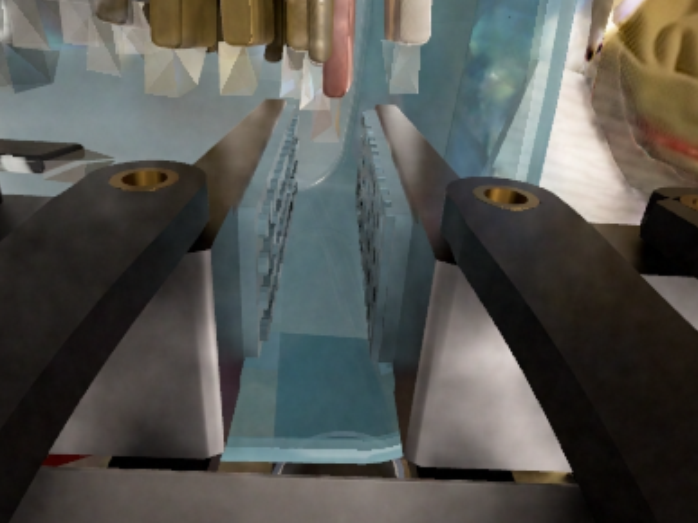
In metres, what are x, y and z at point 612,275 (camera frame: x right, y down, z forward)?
(0.018, 0.001, 0.034)

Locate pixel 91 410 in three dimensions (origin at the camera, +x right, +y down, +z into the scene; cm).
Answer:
(-2.7, 1.5, 5.0)

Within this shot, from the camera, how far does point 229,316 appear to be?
0.05m

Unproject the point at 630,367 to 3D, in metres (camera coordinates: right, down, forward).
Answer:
(0.014, 0.005, 0.025)

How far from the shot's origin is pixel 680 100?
163 mm

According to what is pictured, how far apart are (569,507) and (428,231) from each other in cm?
2.9

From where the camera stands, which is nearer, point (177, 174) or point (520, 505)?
point (520, 505)

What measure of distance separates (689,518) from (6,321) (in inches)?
1.23

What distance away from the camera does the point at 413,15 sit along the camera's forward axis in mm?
114

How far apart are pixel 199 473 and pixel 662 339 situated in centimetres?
2.5

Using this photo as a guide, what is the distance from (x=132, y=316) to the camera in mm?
32

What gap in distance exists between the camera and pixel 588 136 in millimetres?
196

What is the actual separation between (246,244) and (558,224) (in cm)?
3.4

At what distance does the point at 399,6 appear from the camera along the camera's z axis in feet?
0.38

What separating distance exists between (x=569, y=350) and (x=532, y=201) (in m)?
0.02

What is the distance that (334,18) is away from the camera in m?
0.12

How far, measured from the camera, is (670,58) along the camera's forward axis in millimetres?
162

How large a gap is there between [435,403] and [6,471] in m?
0.04

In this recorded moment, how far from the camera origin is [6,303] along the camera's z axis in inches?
1.03

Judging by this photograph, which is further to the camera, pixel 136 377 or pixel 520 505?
pixel 136 377
